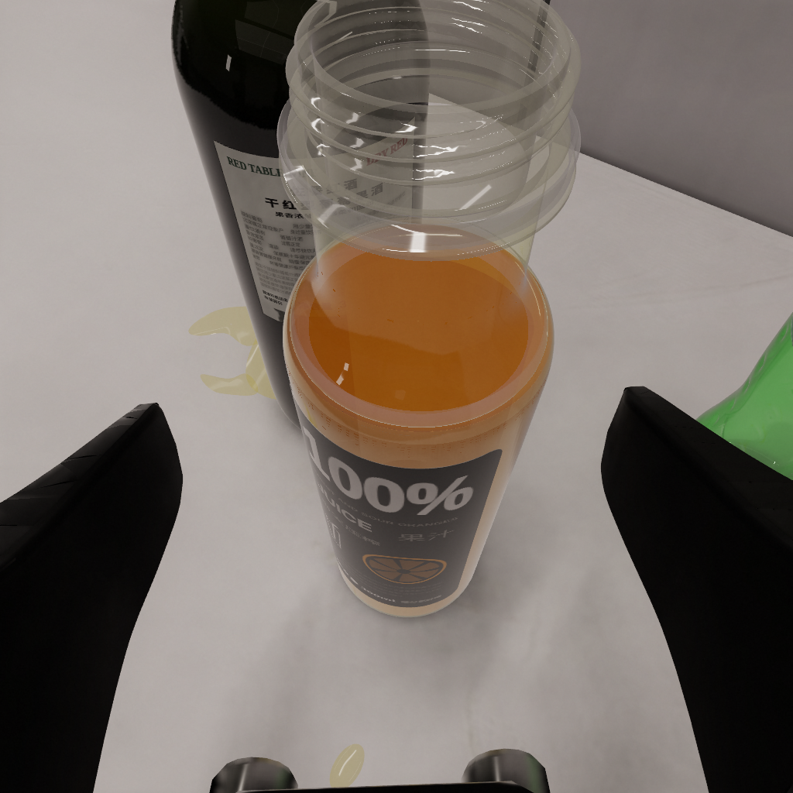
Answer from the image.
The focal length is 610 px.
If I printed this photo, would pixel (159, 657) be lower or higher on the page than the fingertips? Pixel (159, 657) is lower in the photo.
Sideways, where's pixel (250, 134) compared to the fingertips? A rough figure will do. Looks like 0.03m to the left.
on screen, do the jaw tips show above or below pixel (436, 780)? The jaw tips appear above pixel (436, 780) in the photo.
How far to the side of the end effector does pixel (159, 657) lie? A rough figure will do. My estimate is 0.08m to the left.
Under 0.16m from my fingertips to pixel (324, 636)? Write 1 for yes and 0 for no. 1
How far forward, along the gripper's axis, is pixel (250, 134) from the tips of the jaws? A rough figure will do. About 0.04m.
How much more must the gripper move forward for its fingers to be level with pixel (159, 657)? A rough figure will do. 0.03m more.
